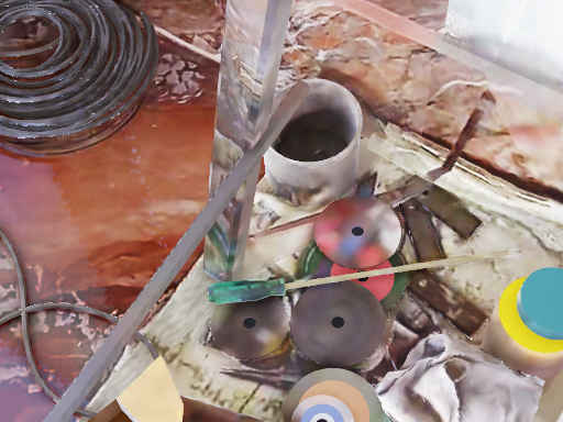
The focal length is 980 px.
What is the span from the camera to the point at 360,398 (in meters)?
1.031

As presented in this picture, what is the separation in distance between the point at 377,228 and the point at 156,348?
0.288m

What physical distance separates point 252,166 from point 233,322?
312 millimetres

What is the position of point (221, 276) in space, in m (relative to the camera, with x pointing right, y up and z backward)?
(-0.067, -0.073, -1.093)

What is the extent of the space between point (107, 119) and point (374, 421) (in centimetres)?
49.5

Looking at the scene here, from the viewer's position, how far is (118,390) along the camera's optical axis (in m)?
1.053

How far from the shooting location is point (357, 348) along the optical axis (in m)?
1.062

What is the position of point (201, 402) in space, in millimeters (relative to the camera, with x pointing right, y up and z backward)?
(-82, -197, -1005)

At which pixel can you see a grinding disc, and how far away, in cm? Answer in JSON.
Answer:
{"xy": [351, 388], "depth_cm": 103.7}

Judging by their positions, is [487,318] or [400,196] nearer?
[487,318]

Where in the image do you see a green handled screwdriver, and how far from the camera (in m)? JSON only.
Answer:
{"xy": [249, 286], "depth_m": 1.082}

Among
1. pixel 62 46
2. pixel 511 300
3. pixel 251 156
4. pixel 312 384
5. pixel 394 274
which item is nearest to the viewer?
pixel 251 156

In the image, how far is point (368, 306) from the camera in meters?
1.085

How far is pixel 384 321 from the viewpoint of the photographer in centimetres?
107.5

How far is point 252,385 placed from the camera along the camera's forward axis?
1.051 m

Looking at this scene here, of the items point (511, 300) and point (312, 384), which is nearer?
point (511, 300)

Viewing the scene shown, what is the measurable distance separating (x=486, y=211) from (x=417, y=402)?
303 millimetres

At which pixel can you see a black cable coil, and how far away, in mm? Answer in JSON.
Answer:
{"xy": [54, 108], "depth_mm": 1226}

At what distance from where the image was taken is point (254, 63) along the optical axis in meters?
0.709

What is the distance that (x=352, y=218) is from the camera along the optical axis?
1.146 meters
